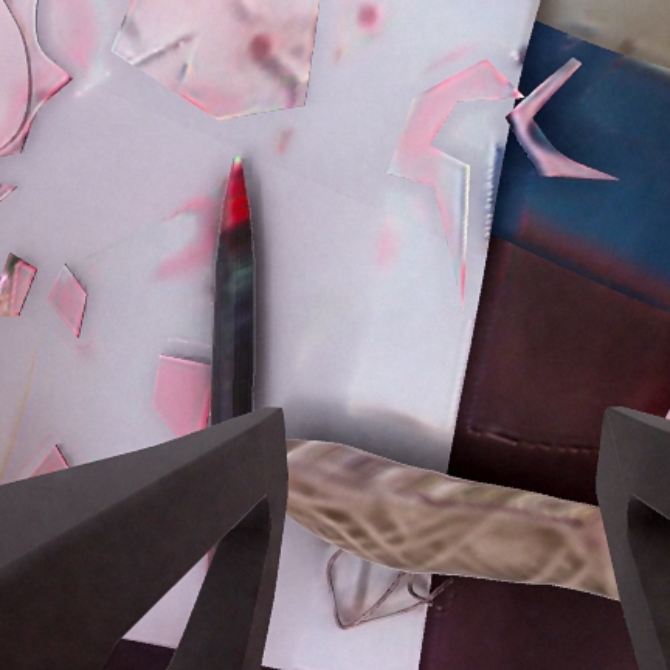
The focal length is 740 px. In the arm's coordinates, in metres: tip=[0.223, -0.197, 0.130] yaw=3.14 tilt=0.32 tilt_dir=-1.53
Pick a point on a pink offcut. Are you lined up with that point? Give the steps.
Pink offcut: at (531, 141)
Where the gripper would land: (430, 363)
Error right in the image ≈ 0.029 m
Error up in the image ≈ 0.063 m
Image right, in the arm's axes = (cos(yaw), sin(yaw)) = (cos(3.14), sin(3.14)) = (-1.000, 0.002)
Image up, in the arm's axes = (-sin(yaw), cos(yaw)) = (-0.002, -1.000)
Move = error right · image right + error up · image up = 0.029 · (-1.000, 0.002) + 0.063 · (-0.002, -1.000) = (-0.029, -0.063) m
New position = tip + move = (0.223, -0.197) + (-0.029, -0.063) = (0.194, -0.260) m
Length of the move = √((-0.029)² + (-0.063)²) = 0.069 m
Lined up (within 0.02 m)? 0.069 ≥ 0.02, so no
